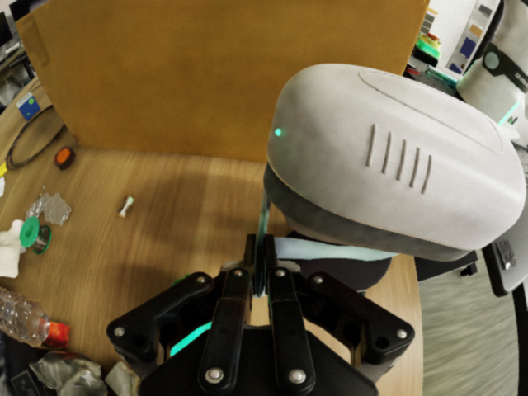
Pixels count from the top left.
TCP to the green spool at (x=35, y=231) along tool axis	0.04 meters
side shift to align with the green spool at (x=35, y=231)	0.31 meters to the left
